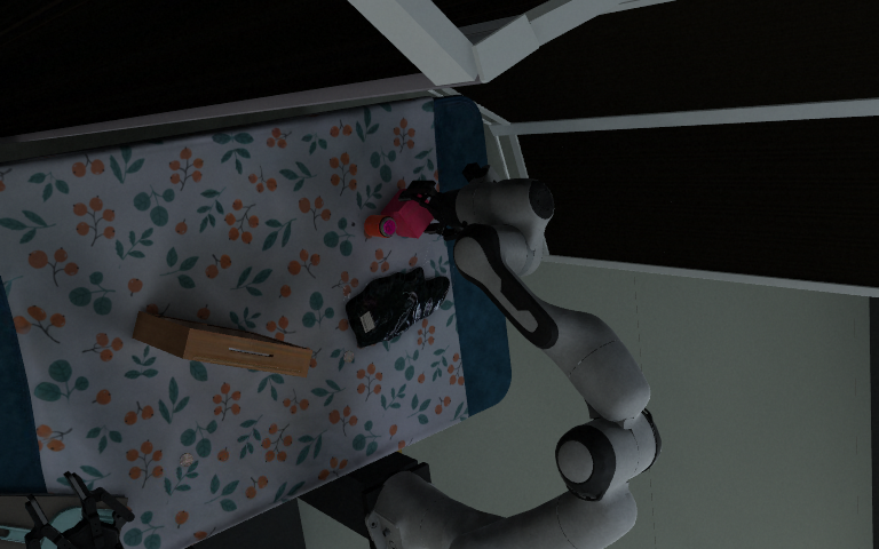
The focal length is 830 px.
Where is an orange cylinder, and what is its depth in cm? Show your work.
Location: (378, 225)
Edge pixels: (363, 226), (397, 226)
Size in the image = 397 − 363 = 34 px
Real size ≈ 7.0 cm
Depth = focal length × real size / size in the image = 830 × 7.0 / 34 = 170.9 cm
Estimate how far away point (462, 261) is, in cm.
144.2
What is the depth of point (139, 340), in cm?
139.5
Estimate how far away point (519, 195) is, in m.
1.462
